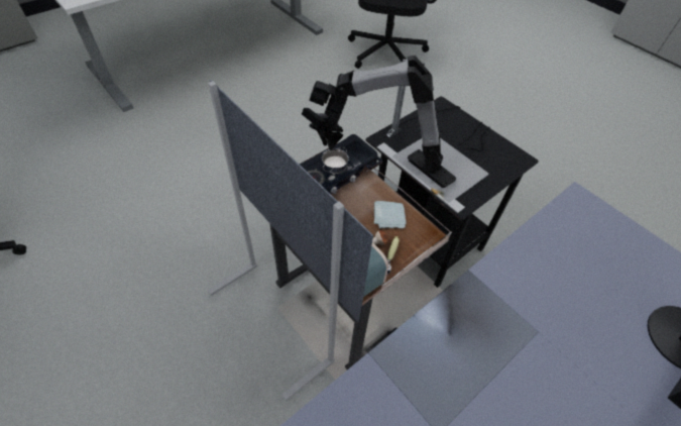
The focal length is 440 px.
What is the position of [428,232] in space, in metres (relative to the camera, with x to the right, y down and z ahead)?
(0.305, 0.067, 1.511)

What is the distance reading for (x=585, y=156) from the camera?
275.9 cm

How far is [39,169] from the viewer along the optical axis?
2532mm

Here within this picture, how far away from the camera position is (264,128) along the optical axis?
2.814 metres

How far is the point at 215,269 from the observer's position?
2169 mm

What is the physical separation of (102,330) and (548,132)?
2822mm

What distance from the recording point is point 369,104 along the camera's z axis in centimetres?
300.5

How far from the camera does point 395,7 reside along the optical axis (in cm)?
288.4

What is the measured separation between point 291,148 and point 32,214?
56.92 inches

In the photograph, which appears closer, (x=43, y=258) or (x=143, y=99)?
(x=43, y=258)

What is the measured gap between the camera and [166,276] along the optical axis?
7.005ft

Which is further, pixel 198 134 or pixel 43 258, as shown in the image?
pixel 198 134

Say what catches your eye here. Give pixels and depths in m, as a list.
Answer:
- light blue cloth [394,218]: 1.531 m

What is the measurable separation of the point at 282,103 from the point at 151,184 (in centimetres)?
102.3

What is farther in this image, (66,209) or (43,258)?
(66,209)

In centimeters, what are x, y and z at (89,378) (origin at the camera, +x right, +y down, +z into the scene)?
(-104.7, 68.7, 183.0)

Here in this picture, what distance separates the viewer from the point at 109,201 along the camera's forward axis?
2405 millimetres

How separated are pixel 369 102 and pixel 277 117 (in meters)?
0.646
